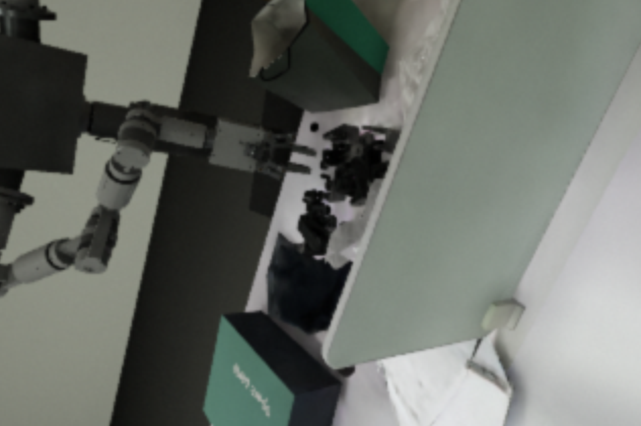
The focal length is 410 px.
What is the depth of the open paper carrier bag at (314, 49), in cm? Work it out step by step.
Actual size ≈ 27.2 cm
Opposite edges: (266, 4), (371, 103)
Apparent size = √((371 − 266)² + (103 − 4)²) = 144 px
Distance from the camera = focal length × actual size / apparent size = 410 × 27.2 / 144 = 77.4 cm
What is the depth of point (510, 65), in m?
0.346
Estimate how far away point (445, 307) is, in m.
0.450
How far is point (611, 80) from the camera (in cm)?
43.8
